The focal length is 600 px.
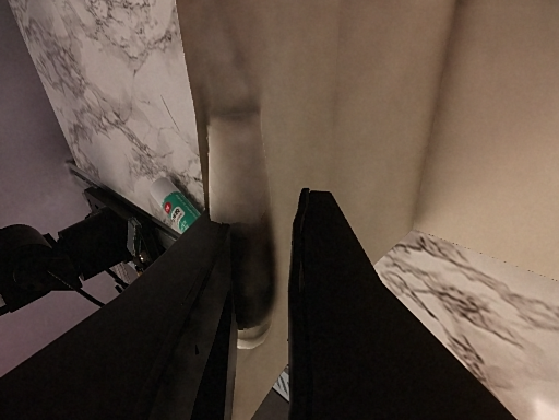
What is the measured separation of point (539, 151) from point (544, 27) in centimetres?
3.5

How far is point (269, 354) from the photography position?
148mm

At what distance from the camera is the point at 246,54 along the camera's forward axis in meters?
0.085

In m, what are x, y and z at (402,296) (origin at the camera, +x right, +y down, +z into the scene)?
(0.057, 0.040, 0.280)

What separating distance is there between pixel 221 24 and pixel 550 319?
0.174 m

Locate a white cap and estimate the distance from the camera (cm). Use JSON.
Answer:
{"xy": [159, 191], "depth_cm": 47.6}

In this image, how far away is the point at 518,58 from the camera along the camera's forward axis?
15.9cm

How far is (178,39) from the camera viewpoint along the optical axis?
1.193 feet

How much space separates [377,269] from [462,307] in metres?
0.052

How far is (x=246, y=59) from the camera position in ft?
0.278

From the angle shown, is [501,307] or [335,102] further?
[501,307]

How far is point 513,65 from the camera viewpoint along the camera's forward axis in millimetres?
160

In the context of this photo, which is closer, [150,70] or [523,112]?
[523,112]

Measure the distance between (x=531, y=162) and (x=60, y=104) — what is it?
65.8cm

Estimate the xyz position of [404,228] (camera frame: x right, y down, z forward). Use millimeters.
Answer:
(42, 6, 204)

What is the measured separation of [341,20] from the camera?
4.85 inches

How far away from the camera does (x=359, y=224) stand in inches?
6.84

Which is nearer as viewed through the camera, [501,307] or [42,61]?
[501,307]
